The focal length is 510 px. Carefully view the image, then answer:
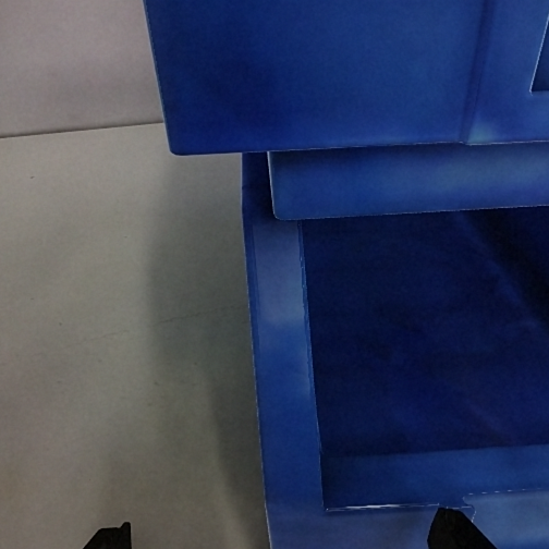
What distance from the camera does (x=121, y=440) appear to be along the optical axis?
190 mm

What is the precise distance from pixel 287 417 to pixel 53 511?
111 millimetres

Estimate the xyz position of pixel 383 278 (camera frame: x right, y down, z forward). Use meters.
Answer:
(0.055, 0.002, 0.257)

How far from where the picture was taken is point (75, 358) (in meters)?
0.224

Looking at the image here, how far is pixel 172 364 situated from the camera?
21.9 centimetres

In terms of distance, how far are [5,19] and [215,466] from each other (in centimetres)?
37.2

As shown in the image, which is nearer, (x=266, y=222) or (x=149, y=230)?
(x=266, y=222)

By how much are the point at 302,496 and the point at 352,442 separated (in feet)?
0.268

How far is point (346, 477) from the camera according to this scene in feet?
0.369

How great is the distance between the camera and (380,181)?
8.6 centimetres

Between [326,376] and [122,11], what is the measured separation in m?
0.333

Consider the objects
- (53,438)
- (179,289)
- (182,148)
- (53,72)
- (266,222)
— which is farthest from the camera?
(53,72)

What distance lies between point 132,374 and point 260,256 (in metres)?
0.136

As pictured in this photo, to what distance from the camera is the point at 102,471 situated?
180mm

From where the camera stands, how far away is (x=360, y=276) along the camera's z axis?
0.259 metres

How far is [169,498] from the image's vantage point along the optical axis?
171 mm

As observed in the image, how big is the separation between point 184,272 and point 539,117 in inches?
8.84

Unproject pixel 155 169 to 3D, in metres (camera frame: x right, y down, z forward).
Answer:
(-0.086, -0.076, 0.372)

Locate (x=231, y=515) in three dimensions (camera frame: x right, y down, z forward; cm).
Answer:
(-1.4, 7.8, 16.6)

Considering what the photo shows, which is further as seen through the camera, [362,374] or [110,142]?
[110,142]

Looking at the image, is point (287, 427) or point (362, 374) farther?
point (362, 374)

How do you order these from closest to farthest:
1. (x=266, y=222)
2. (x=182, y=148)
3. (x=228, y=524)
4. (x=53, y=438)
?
(x=182, y=148) → (x=266, y=222) → (x=228, y=524) → (x=53, y=438)

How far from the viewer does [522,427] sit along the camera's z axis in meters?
0.185
